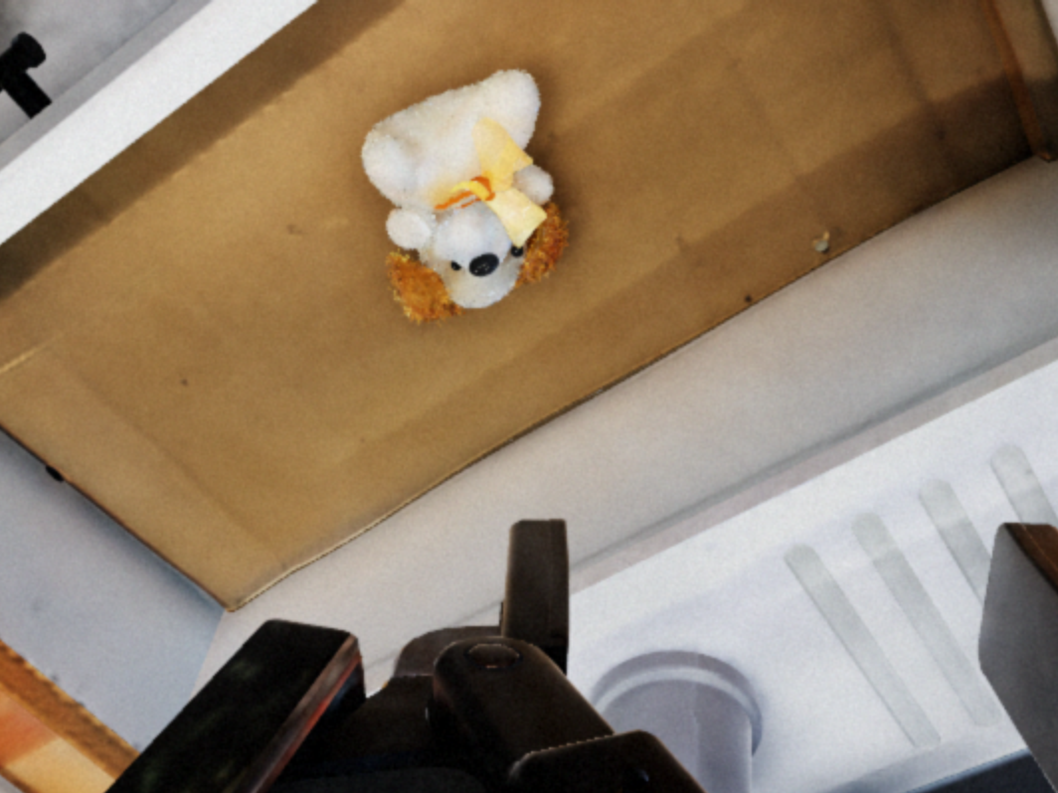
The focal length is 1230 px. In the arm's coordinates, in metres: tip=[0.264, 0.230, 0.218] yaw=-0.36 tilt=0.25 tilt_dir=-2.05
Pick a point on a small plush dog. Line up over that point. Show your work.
Small plush dog: pixel (448, 138)
Where the gripper would land: (700, 88)
Gap right in the picture ~ -0.066 m
Gap up in the picture ~ -0.004 m
Picture right, in the arm's axes = (cos(yaw), sin(yaw)) = (cos(-0.36), sin(-0.36)) = (0.936, -0.352)
Picture up, in the arm's axes = (-sin(yaw), cos(yaw)) = (0.352, 0.936)
Move = gap right * picture right + gap up * picture up = -0.066 * (0.936, -0.352) + (-0.004) * (0.352, 0.936) = (-0.063, 0.019) m
Goal = tip + move = (0.264, 0.230) + (-0.063, 0.019) = (0.201, 0.249) m
Distance to move = sqrt((-0.063)**2 + 0.019**2) = 0.066 m
Lined up already (within 0.02 m)? 0.066 >= 0.02, so no
